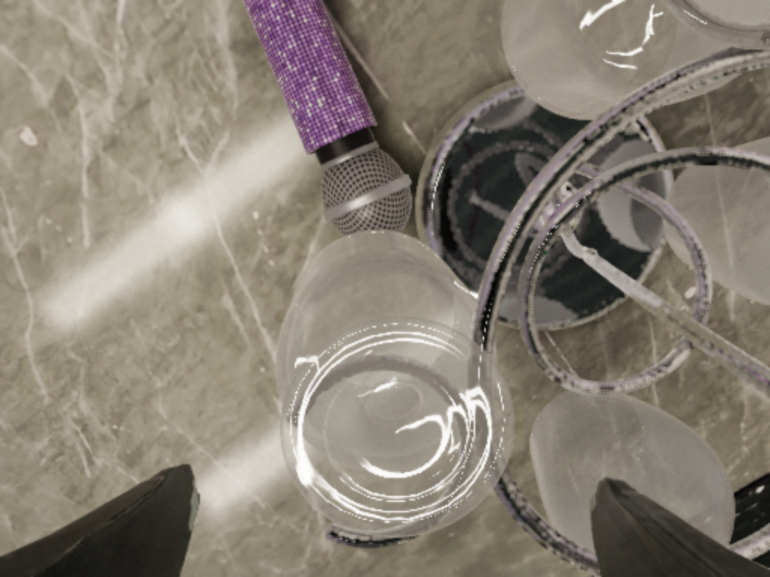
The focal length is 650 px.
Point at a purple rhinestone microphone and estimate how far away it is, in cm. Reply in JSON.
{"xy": [333, 135], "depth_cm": 33.0}
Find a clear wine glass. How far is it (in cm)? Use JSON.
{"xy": [408, 427], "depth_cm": 15.4}
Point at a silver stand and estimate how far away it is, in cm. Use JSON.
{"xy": [525, 209], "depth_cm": 14.4}
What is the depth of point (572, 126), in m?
0.350
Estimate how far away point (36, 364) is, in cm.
40.4
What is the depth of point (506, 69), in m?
0.365
